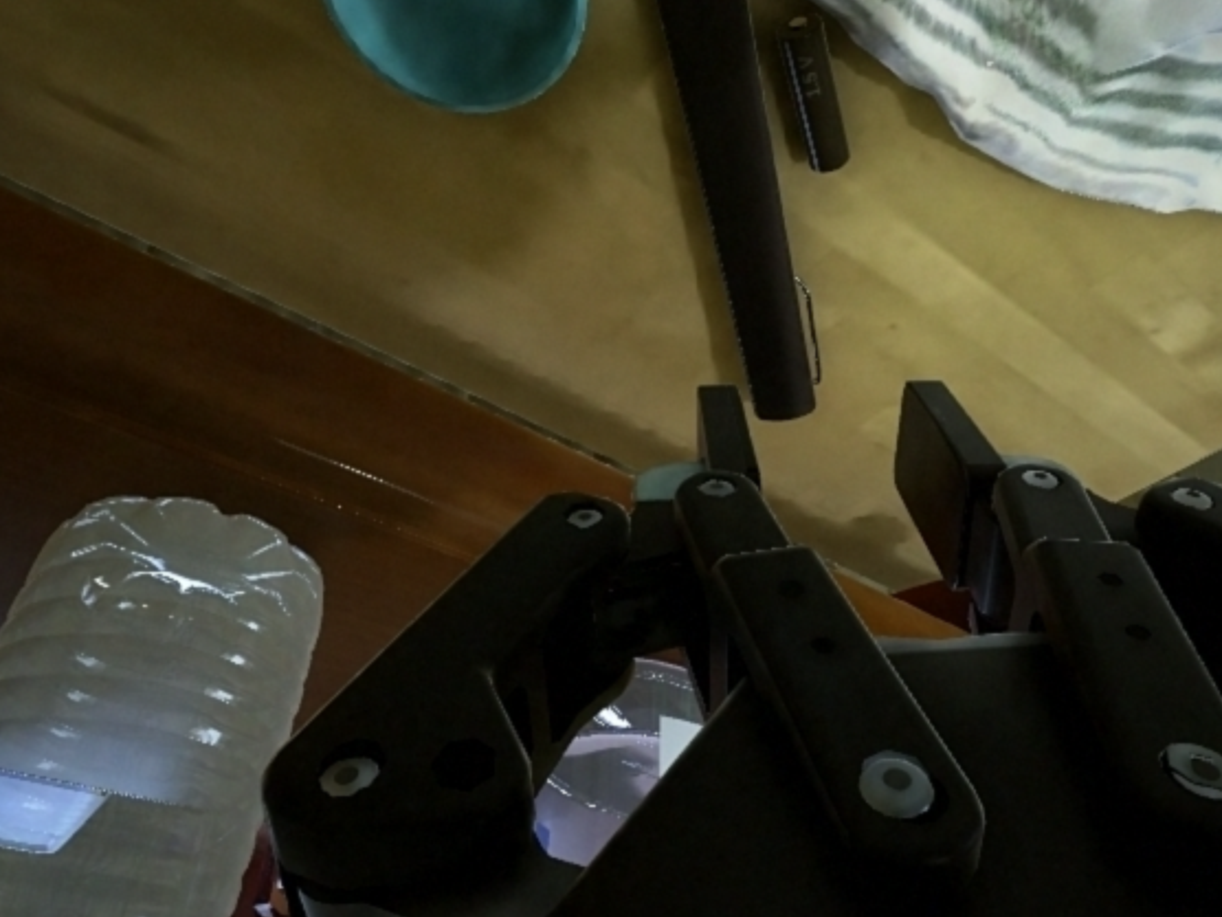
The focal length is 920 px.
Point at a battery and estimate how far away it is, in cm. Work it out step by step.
Location: (827, 126)
Endpoints: (796, 15), (835, 171)
Apparent span = √((835 - 796)² + (171 - 15)²) = 161 px
Actual span ≈ 5.1 cm
Depth = focal length × actual span / apparent span = 920 × 5.1 / 161 = 29.1 cm
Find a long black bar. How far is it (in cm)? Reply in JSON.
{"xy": [728, 119], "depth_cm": 29.4}
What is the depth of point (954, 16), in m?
0.271
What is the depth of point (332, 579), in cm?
24.6
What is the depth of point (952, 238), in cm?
35.1
